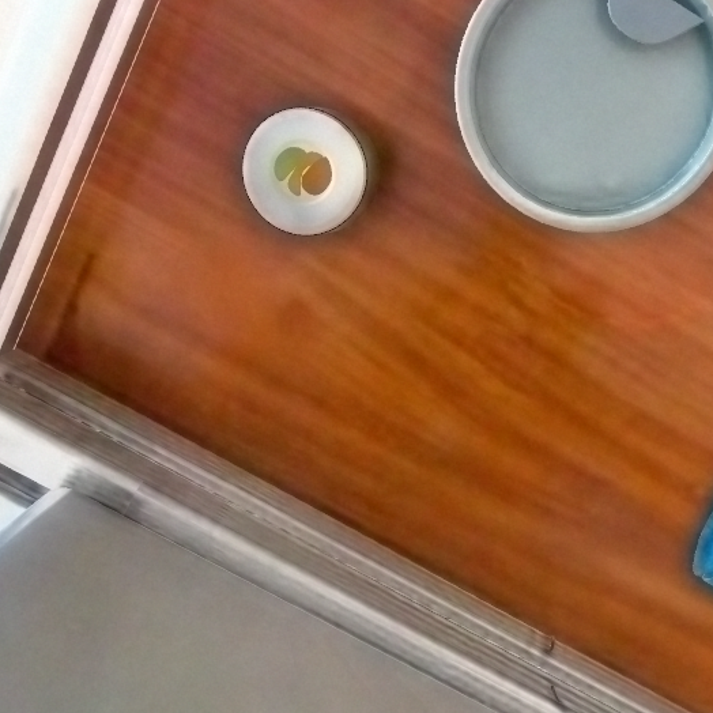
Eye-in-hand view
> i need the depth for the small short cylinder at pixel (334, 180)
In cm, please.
24.0 cm
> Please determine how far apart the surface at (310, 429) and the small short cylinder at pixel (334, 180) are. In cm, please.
9.0 cm
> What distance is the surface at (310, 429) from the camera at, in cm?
29.3 cm
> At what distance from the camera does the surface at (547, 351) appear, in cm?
27.1 cm
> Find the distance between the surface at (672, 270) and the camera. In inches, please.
10.1 in
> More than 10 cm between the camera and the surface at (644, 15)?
yes
